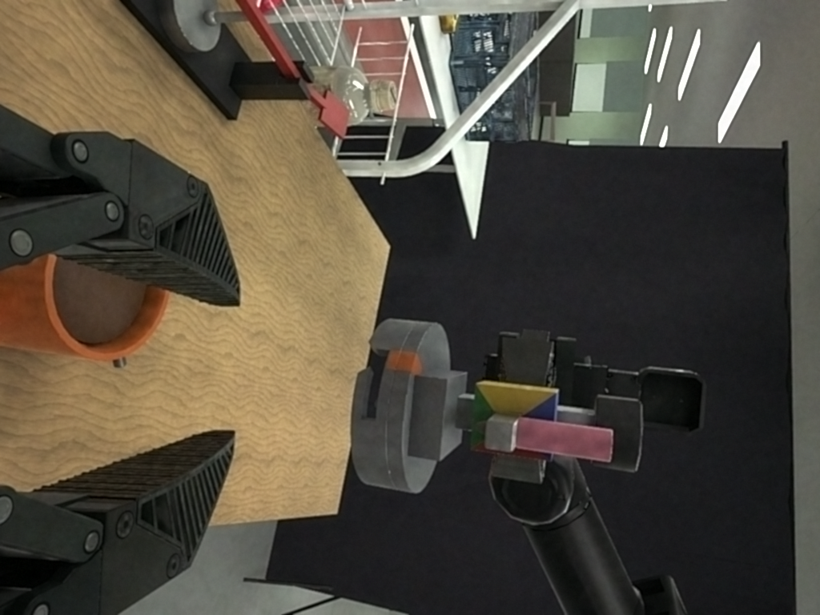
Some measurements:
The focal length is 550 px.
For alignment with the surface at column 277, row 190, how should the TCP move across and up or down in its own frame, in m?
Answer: Go 0.094 m to the left and 0.157 m up.
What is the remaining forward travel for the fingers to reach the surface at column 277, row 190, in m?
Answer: 0.272 m or so.
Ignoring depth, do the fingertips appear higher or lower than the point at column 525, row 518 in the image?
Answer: In the image, the fingertips appear higher than the point at column 525, row 518.
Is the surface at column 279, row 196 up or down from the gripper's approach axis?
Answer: For pointing at the surface at column 279, row 196, the required vertical shift in the gripper's frame is up.
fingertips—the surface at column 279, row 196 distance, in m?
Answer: About 0.329 m.
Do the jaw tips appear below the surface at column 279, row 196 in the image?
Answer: Yes.
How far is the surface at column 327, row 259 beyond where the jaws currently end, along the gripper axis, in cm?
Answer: I'd say 39.8 cm.
